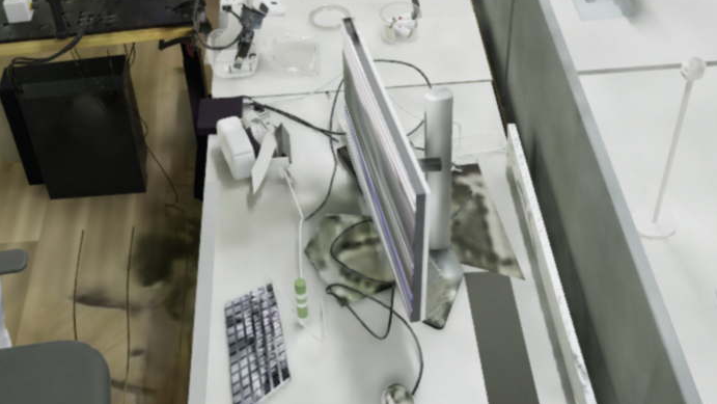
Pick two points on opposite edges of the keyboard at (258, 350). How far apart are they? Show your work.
Real size ~ 11.8 cm
Endpoints: (228, 353), (285, 348)
Apparent size = sqrt((285 - 228)**2 + (353 - 348)**2) = 57 px
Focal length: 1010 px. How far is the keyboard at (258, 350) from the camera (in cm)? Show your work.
Distance = focal length * real size / apparent size = 1010 * 11.8 / 57 = 209.1 cm
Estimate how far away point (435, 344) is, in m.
2.077
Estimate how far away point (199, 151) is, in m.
3.674
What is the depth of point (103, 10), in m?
3.104
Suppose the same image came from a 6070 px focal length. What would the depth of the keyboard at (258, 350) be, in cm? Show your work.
Distance = focal length * real size / apparent size = 6070 * 11.8 / 57 = 1256.6 cm
